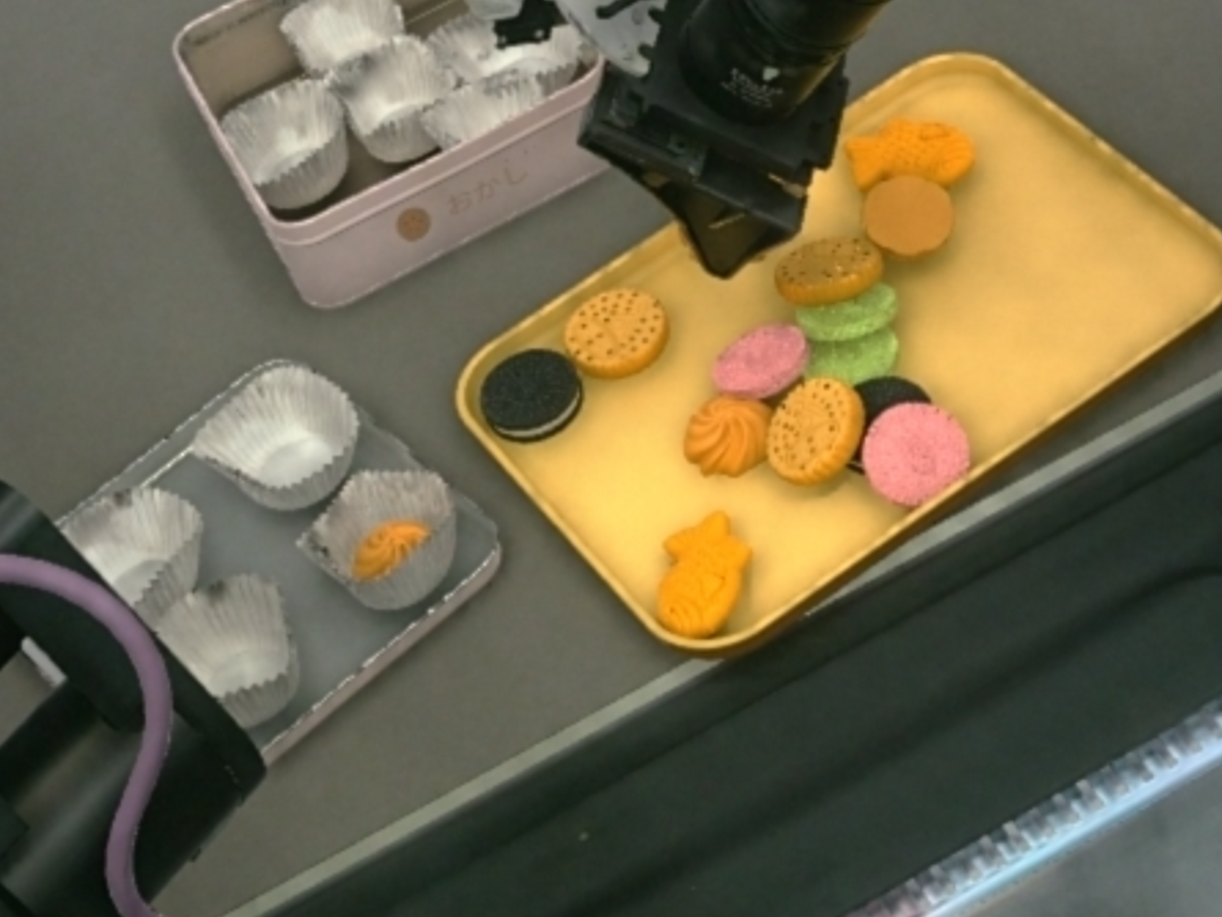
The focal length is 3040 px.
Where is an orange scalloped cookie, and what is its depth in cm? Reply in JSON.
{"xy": [726, 426], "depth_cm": 131.7}
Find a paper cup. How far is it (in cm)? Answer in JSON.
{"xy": [286, 446], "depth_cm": 140.3}
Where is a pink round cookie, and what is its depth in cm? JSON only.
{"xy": [764, 363], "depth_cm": 133.9}
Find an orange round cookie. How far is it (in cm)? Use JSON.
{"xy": [830, 415], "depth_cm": 129.4}
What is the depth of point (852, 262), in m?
1.360
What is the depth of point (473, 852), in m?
1.238
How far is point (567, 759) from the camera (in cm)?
125.8
